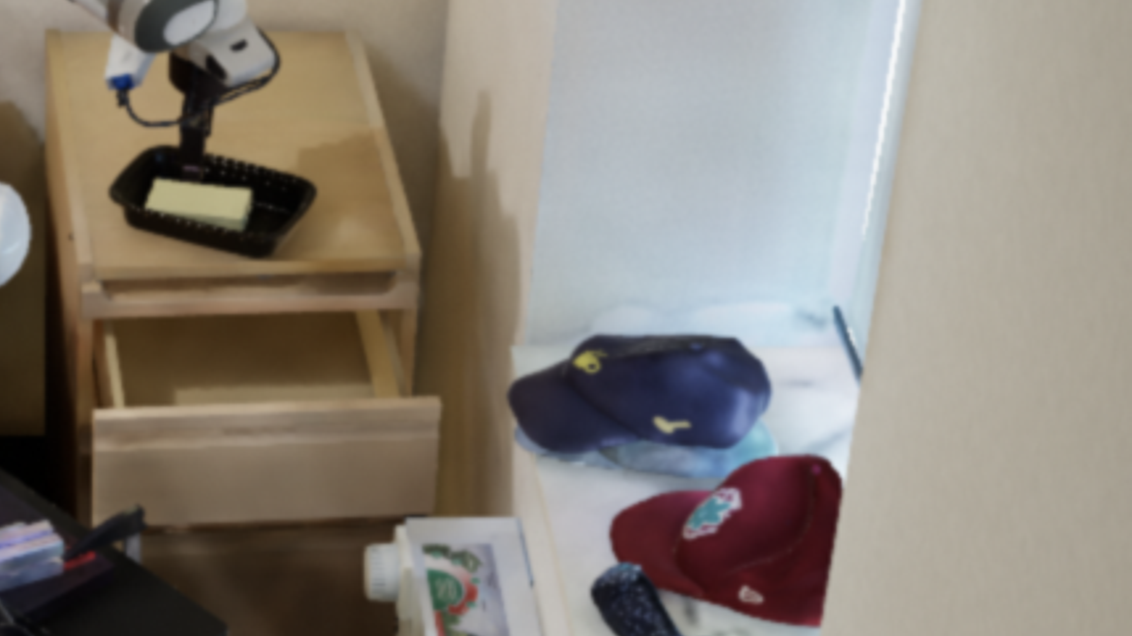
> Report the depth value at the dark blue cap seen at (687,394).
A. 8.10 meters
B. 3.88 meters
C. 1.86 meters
B. 3.88 meters
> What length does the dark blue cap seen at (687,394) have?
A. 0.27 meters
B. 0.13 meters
A. 0.27 meters
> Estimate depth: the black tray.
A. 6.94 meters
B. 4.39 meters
B. 4.39 meters
